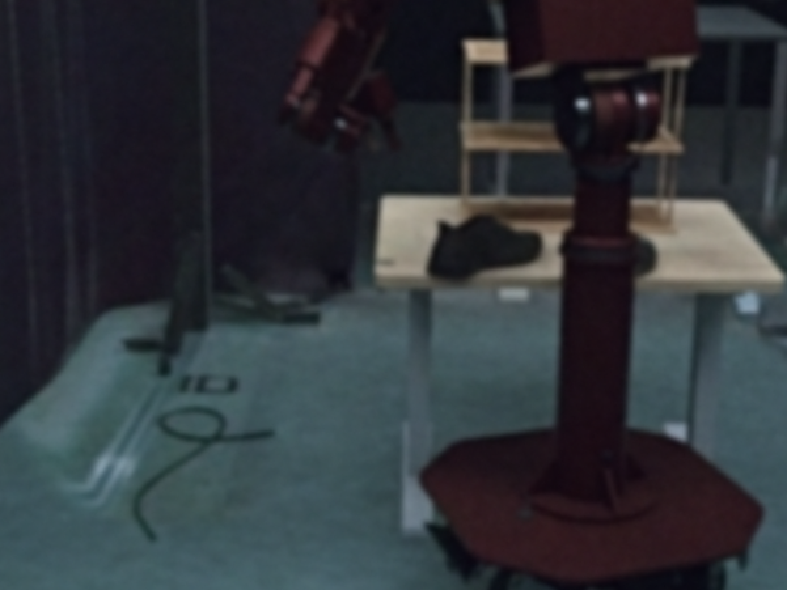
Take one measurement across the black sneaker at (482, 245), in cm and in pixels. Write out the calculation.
Physical size ≈ 11.1 cm
Edge pixels: (477, 214), (486, 270)
Size in the image = sqrt((486 - 477)^2 + (270 - 214)^2) = 57 px
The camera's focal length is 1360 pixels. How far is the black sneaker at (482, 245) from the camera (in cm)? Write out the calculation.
Distance = focal length * physical size / size in the image = 1360 * 11.1 / 57 = 264.8 cm
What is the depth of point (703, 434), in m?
3.005
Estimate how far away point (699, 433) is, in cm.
300.4
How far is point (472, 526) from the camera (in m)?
2.369
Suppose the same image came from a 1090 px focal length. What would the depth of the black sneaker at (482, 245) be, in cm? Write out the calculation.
Distance = focal length * physical size / size in the image = 1090 * 11.1 / 57 = 212.3 cm
